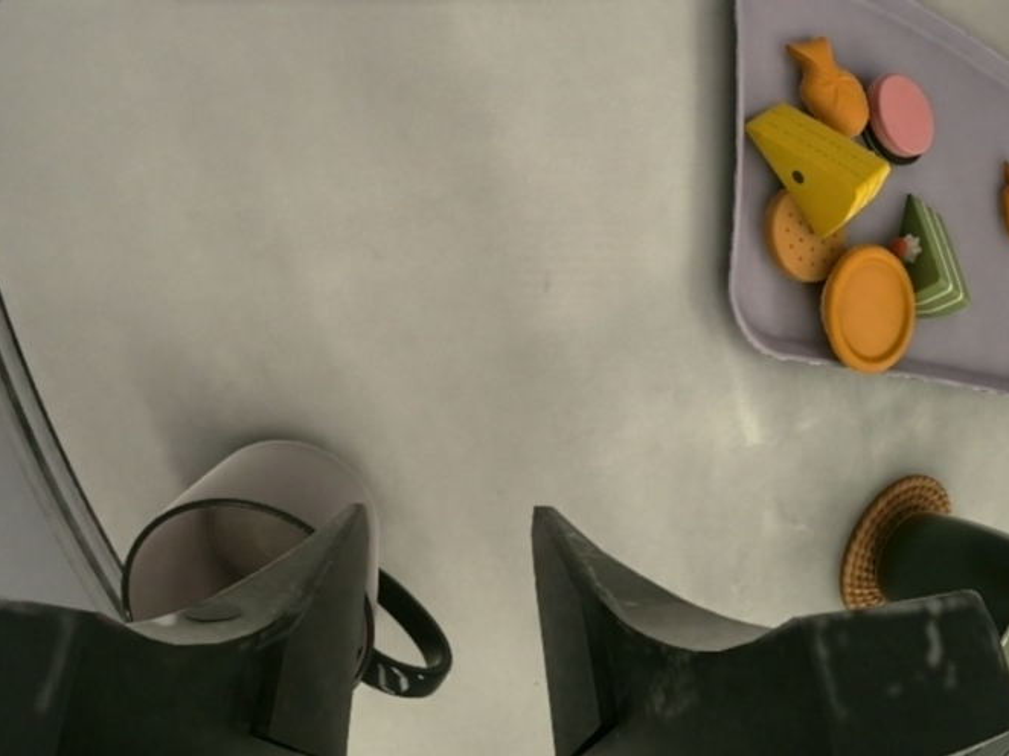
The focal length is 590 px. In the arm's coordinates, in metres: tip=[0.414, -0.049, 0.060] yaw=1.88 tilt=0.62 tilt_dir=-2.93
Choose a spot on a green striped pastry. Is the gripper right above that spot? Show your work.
Green striped pastry: at (930, 237)
Where the gripper would land: (434, 403)
Offset right in the picture ≈ 0.255 m
Offset up in the picture ≈ 0.093 m
Picture right, in the arm's axes = (cos(yaw), sin(yaw)) = (cos(1.88), sin(1.88)) = (-0.304, 0.953)
Picture up, in the arm's axes = (-sin(yaw), cos(yaw)) = (-0.953, -0.304)
Move = offset right * picture right + offset up * picture up = 0.255 * (-0.304, 0.953) + 0.093 * (-0.953, -0.304) = (-0.166, 0.215) m
New position = tip + move = (0.414, -0.049) + (-0.166, 0.215) = (0.248, 0.166) m
Length of the move = sqrt((-0.166)^2 + 0.215^2) = 0.272 m
Lined up (within 0.02 m)? 0.272 >= 0.02, so no
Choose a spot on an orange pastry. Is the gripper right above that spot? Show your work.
Orange pastry: at (836, 86)
Where the gripper would land: (434, 403)
Offset right in the picture ≈ 0.193 m
Offset up in the picture ≈ 0.162 m
Picture right, in the arm's axes = (cos(yaw), sin(yaw)) = (cos(1.88), sin(1.88)) = (-0.304, 0.953)
Picture up, in the arm's axes = (-sin(yaw), cos(yaw)) = (-0.953, -0.304)
Move = offset right * picture right + offset up * picture up = 0.193 * (-0.304, 0.953) + 0.162 * (-0.953, -0.304) = (-0.213, 0.135) m
New position = tip + move = (0.414, -0.049) + (-0.213, 0.135) = (0.201, 0.086) m
Length of the move = sqrt((-0.213)^2 + 0.135^2) = 0.252 m
Lined up (within 0.02 m)? 0.252 >= 0.02, so no
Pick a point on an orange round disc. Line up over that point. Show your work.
Orange round disc: at (864, 329)
Where the gripper would land: (434, 403)
Offset right in the picture ≈ 0.206 m
Offset up in the picture ≈ 0.040 m
Picture right, in the arm's axes = (cos(yaw), sin(yaw)) = (cos(1.88), sin(1.88)) = (-0.304, 0.953)
Picture up, in the arm's axes = (-sin(yaw), cos(yaw)) = (-0.953, -0.304)
Move = offset right * picture right + offset up * picture up = 0.206 * (-0.304, 0.953) + 0.040 * (-0.953, -0.304) = (-0.101, 0.184) m
New position = tip + move = (0.414, -0.049) + (-0.101, 0.184) = (0.313, 0.135) m
Length of the move = sqrt((-0.101)^2 + 0.184^2) = 0.210 m
Lined up to begin with (within 0.02 m)? 0.210 >= 0.02, so no
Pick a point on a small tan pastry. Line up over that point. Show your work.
Small tan pastry: at (797, 240)
Where the gripper would land: (434, 403)
Offset right in the picture ≈ 0.169 m
Offset up in the picture ≈ 0.081 m
Picture right, in the arm's axes = (cos(yaw), sin(yaw)) = (cos(1.88), sin(1.88)) = (-0.304, 0.953)
Picture up, in the arm's axes = (-sin(yaw), cos(yaw)) = (-0.953, -0.304)
Move = offset right * picture right + offset up * picture up = 0.169 * (-0.304, 0.953) + 0.081 * (-0.953, -0.304) = (-0.129, 0.136) m
New position = tip + move = (0.414, -0.049) + (-0.129, 0.136) = (0.285, 0.087) m
Length of the move = sqrt((-0.129)^2 + 0.136^2) = 0.187 m
Lined up to begin with (within 0.02 m)? 0.187 >= 0.02, so no
